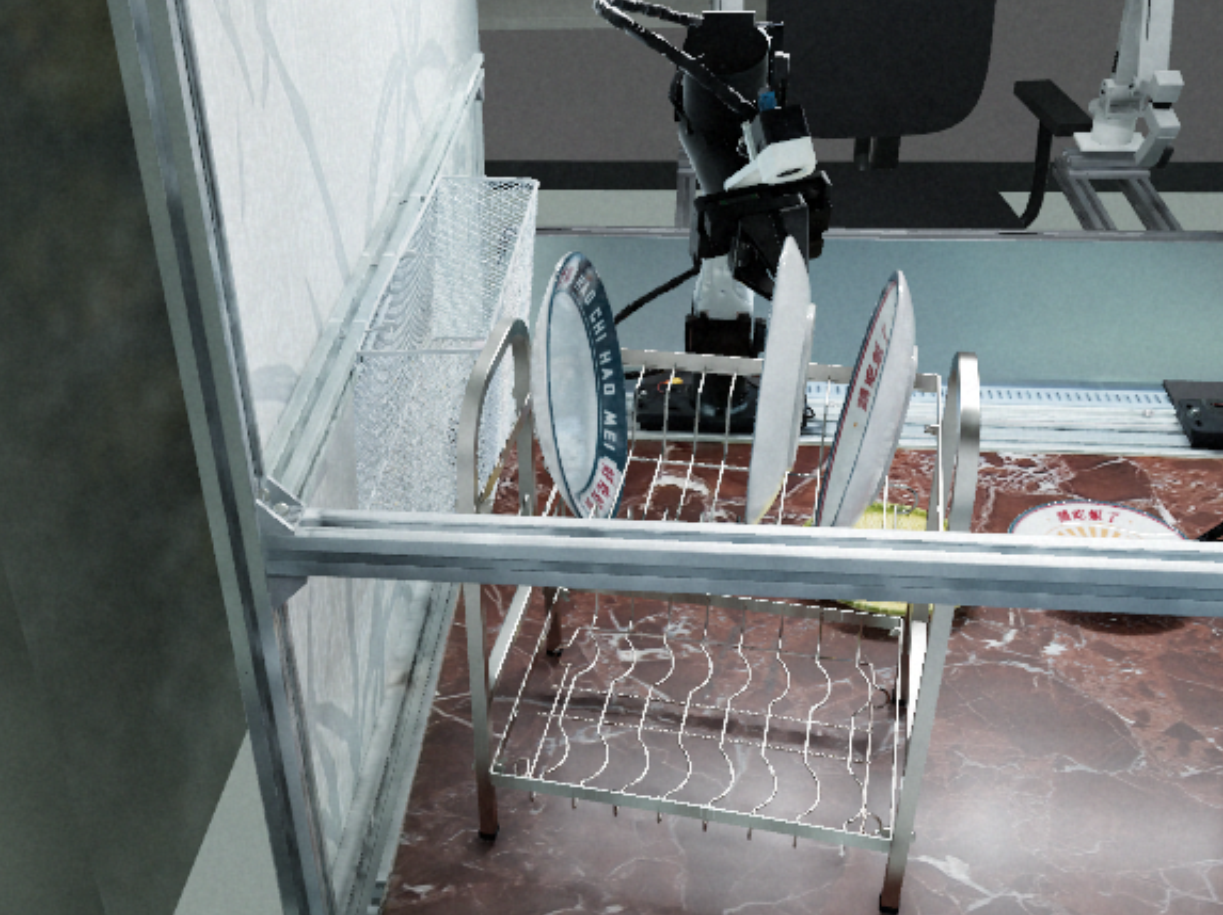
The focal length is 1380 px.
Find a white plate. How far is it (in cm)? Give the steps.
Position in the image: (775, 416)
Edges: (764, 513), (801, 256)
Size in the image = sqrt((801 - 764)^2 + (513 - 256)^2) = 260 px
Actual size: about 17.1 cm
Distance = focal length * actual size / size in the image = 1380 * 17.1 / 260 = 90.8 cm
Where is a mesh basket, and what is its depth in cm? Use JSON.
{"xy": [419, 280], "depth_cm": 129.9}
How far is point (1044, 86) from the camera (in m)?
2.752
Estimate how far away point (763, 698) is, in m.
1.226
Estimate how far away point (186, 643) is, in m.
1.157
